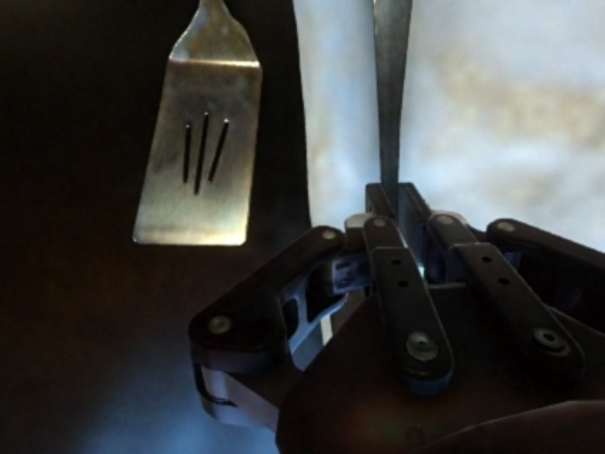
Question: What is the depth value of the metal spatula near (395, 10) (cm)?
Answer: I'd estimate 13.7 cm.

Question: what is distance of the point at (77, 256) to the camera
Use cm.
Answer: I'd estimate 24.0 cm.

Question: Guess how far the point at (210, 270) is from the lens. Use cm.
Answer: Close to 24.0 cm.

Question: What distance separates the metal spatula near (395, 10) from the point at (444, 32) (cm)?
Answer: About 4.5 cm, straight-line.

